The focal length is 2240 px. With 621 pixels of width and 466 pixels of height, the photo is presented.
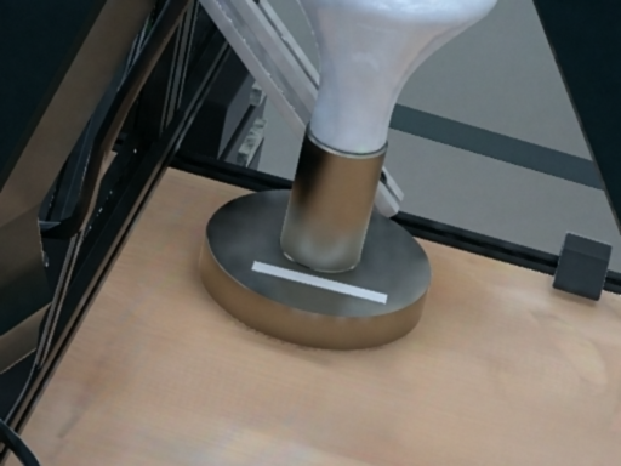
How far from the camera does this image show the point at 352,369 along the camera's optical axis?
3.152 feet

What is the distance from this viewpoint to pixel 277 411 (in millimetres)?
923

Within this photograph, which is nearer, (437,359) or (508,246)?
(437,359)

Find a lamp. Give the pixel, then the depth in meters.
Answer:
(362, 267), 0.995 meters

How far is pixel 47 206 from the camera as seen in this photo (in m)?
0.883

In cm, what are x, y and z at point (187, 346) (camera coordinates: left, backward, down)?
(5.2, -95.1, 4.8)

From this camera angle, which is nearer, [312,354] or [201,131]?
[312,354]

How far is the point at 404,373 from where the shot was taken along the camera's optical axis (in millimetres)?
966

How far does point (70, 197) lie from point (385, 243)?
0.186 metres

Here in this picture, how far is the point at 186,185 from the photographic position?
1.065 m

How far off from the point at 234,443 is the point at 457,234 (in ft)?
0.725

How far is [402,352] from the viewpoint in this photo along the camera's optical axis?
98.0cm

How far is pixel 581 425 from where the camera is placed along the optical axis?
96.0cm

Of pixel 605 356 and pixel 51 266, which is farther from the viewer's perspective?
pixel 605 356

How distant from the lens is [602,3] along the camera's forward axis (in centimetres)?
51.3

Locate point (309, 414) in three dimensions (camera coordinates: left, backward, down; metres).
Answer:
(0.000, -0.927, 0.075)

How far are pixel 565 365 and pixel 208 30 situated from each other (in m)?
0.293

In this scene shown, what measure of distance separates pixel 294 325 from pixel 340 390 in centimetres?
3.6
